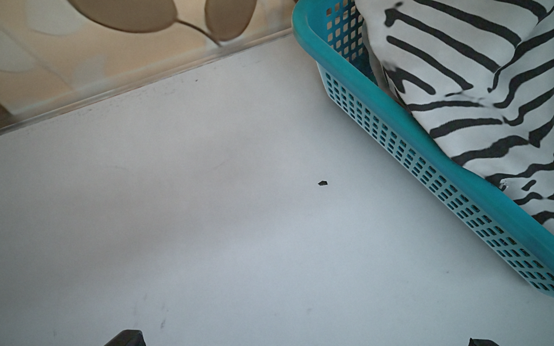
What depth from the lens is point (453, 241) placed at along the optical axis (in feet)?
0.968

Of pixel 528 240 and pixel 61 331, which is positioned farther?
pixel 61 331

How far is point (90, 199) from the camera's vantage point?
1.091 feet

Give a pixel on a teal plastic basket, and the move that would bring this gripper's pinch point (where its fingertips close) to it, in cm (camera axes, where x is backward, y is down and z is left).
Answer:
[305, 28], offset (-17.3, -17.1, -1.6)

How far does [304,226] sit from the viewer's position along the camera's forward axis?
309mm

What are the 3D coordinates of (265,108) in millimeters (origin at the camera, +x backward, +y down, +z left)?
(-367, -74, 13)

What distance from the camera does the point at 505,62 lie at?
8.08 inches

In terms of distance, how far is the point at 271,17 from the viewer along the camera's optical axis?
16.75 inches

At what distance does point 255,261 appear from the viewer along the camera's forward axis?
29.7cm

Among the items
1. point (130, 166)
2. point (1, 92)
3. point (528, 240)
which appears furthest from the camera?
point (1, 92)

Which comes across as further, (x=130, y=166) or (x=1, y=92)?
(x=1, y=92)

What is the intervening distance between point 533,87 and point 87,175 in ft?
1.308

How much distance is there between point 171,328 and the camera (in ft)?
0.912

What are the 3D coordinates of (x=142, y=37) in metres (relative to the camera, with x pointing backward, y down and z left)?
(-0.380, -0.161, 0.160)

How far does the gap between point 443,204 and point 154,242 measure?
0.282 m

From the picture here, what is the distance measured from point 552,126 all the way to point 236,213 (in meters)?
0.257

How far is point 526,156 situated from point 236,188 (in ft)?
0.777

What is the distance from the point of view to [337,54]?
0.824 ft
